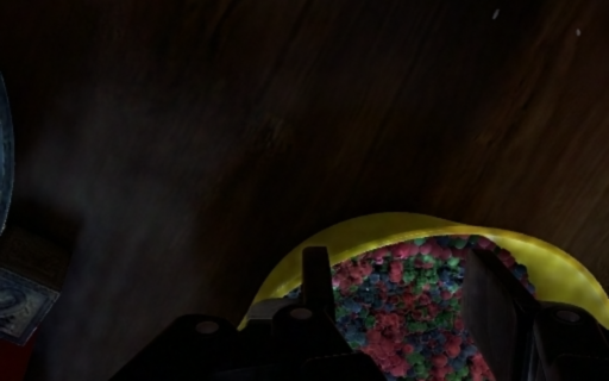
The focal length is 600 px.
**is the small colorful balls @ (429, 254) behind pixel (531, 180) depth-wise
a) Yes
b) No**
b)

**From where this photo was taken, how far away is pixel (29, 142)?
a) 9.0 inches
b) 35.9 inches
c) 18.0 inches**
a)

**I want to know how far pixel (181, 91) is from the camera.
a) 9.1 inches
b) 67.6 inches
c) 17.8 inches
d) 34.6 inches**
a)

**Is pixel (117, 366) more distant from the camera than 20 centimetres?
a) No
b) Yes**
b)

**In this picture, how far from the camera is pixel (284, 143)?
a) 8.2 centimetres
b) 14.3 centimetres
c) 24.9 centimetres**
c)

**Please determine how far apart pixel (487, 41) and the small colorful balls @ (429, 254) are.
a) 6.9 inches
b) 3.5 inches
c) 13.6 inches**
b)

